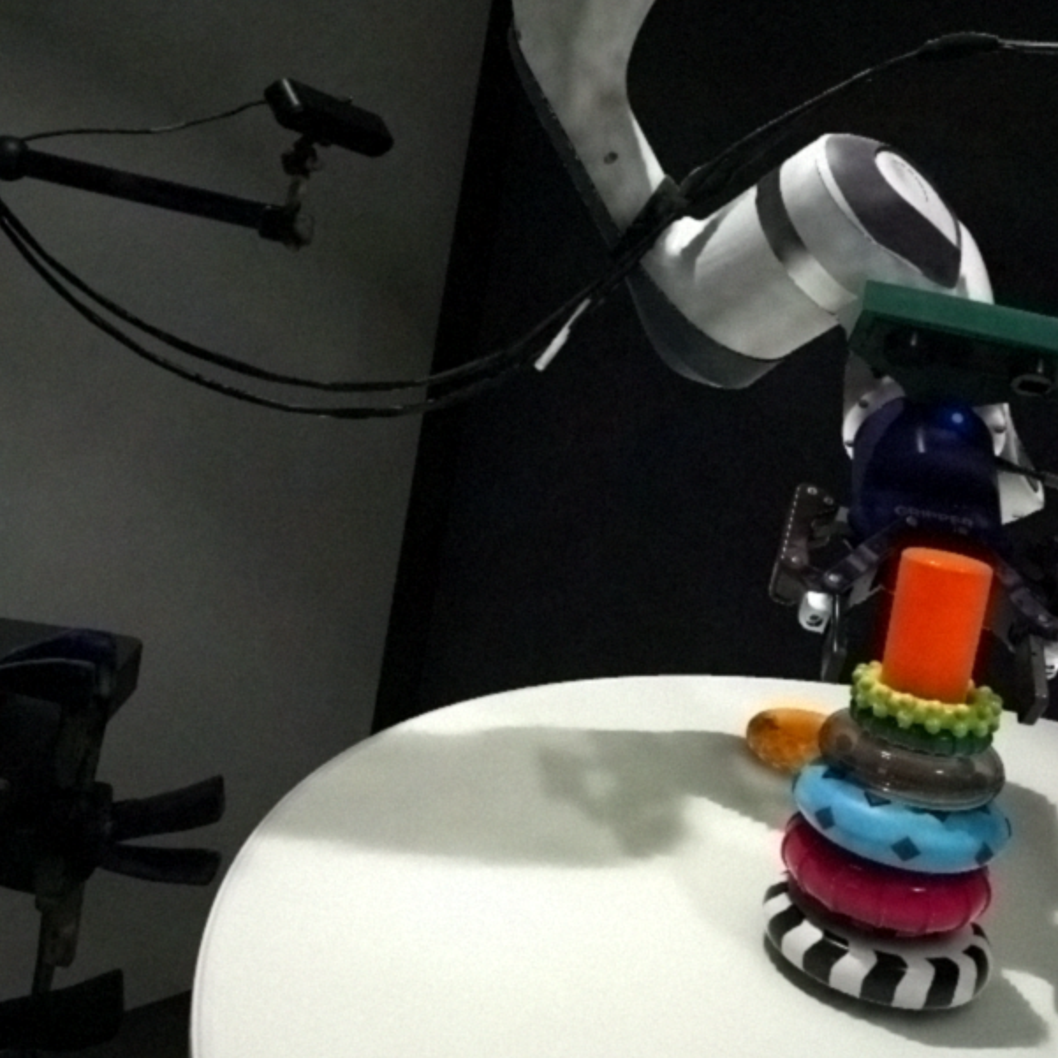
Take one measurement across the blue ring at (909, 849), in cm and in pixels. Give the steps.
True span ≈ 9.3 cm
Opposite edges: (792, 793), (1003, 849)
Span in pixels = √((1003 - 792)² + (849 - 793)²) = 218 px
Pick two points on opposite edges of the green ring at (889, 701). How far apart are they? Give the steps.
True span ≈ 6.6 cm
Opposite edges: (850, 687), (999, 716)
Span in pixels = √((999 - 850)² + (716 - 687)²) = 152 px
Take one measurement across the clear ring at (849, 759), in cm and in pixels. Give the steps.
True span ≈ 8.0 cm
Opposite edges: (818, 741), (1001, 789)
Span in pixels = √((1001 - 818)² + (789 - 741)²) = 189 px
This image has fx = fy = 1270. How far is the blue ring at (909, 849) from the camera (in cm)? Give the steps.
Distance = focal length · true span / span in pixels = 1270 · 9.3 / 218 = 54.2 cm
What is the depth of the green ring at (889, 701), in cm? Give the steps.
Distance = focal length · true span / span in pixels = 1270 · 6.6 / 152 = 55.1 cm
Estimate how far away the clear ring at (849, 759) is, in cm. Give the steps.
Distance = focal length · true span / span in pixels = 1270 · 8.0 / 189 = 53.8 cm
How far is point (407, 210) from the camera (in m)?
2.25
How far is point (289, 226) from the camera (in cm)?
114.6
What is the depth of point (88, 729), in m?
0.80
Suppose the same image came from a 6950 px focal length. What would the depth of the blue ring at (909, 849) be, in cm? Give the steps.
Distance = focal length · true span / span in pixels = 6950 · 9.3 / 218 = 296.5 cm
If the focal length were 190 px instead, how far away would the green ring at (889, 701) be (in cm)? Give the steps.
Distance = focal length · true span / span in pixels = 190 · 6.6 / 152 = 8.2 cm
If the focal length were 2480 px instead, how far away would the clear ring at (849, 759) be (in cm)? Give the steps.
Distance = focal length · true span / span in pixels = 2480 · 8.0 / 189 = 105.0 cm
